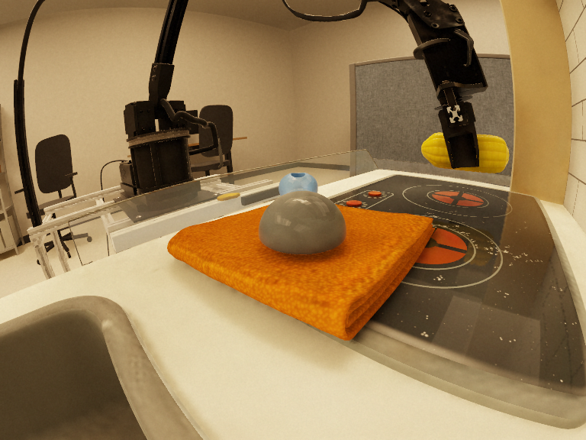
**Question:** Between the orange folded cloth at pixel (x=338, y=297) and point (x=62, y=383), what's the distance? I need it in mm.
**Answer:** 139mm

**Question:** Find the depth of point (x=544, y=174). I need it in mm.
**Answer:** 186mm

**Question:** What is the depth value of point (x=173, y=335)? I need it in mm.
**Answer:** 78mm

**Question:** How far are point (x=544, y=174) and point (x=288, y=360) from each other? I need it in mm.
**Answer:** 316mm

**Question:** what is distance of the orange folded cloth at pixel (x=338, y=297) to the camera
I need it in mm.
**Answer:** 71mm

